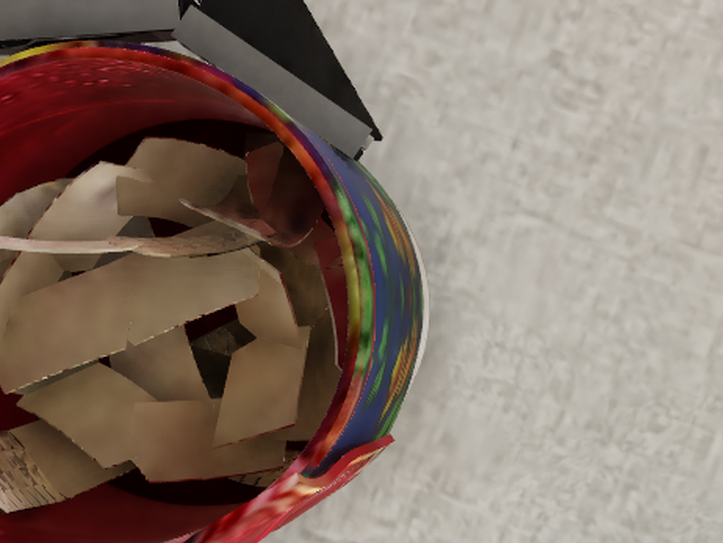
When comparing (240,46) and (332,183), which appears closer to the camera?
(332,183)

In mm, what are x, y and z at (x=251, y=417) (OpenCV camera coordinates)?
(-19, 25, 198)

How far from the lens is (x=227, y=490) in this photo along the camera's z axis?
0.719 feet

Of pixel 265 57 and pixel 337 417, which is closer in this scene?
pixel 337 417

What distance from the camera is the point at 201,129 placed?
0.223 metres

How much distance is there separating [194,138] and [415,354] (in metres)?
0.059

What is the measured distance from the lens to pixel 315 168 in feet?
0.543

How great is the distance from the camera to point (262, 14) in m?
0.194

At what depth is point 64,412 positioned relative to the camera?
0.660 feet

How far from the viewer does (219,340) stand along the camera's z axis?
0.217 metres

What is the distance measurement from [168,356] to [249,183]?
35mm

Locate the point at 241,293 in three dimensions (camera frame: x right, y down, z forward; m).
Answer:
(-0.019, 0.004, 0.190)

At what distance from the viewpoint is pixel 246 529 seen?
0.544ft

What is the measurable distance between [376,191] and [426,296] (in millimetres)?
36

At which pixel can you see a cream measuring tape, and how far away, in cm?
(152, 381), 21.3 cm

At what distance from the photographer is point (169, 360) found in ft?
0.696

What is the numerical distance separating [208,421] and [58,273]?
0.127ft
